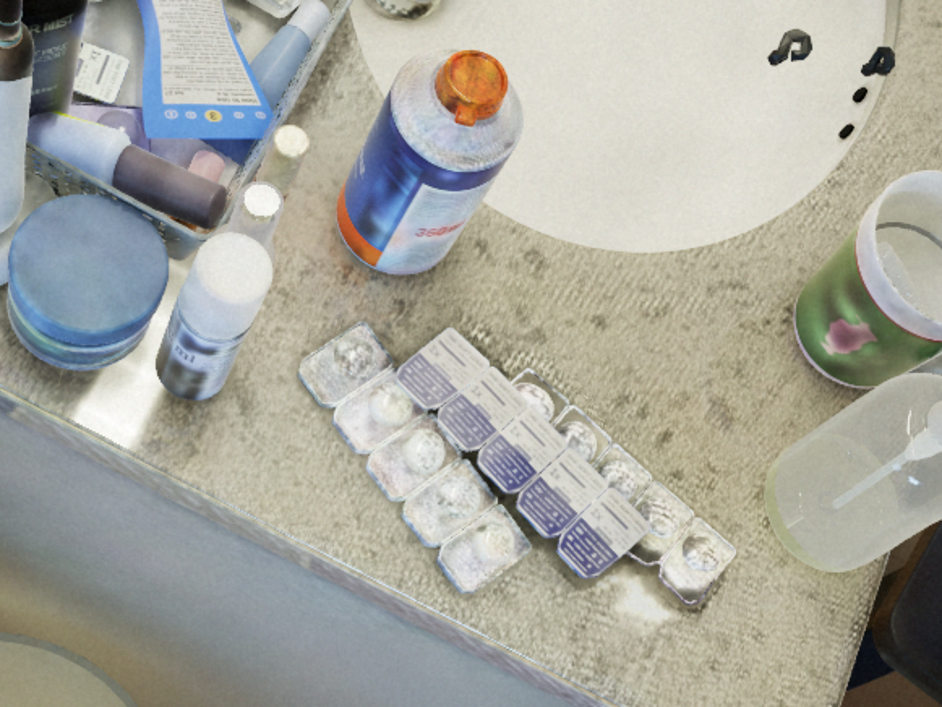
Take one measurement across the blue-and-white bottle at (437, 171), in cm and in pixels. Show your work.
Actual size ≈ 6.4 cm
Endpoints: (370, 129), (482, 199)
Size in the image = √((482 - 370)² + (199 - 129)²) = 132 px
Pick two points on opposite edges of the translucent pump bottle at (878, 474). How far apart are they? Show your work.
Actual size ≈ 7.1 cm
Endpoints: (841, 411), (913, 534)
Size in the image = √((913 - 841)² + (534 - 411)²) = 143 px
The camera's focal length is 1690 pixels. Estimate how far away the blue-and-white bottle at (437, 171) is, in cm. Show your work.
Distance from the camera = focal length × actual size / size in the image = 1690 × 6.4 / 132 = 81.9 cm
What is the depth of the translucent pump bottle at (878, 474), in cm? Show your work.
Distance from the camera = focal length × actual size / size in the image = 1690 × 7.1 / 143 = 83.9 cm
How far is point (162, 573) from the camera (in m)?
1.080
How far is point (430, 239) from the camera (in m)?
0.854
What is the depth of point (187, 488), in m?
0.821
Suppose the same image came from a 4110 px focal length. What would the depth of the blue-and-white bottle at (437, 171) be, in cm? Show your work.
Distance from the camera = focal length × actual size / size in the image = 4110 × 6.4 / 132 = 199.3 cm
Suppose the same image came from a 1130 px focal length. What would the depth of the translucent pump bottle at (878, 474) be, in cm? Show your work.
Distance from the camera = focal length × actual size / size in the image = 1130 × 7.1 / 143 = 56.1 cm
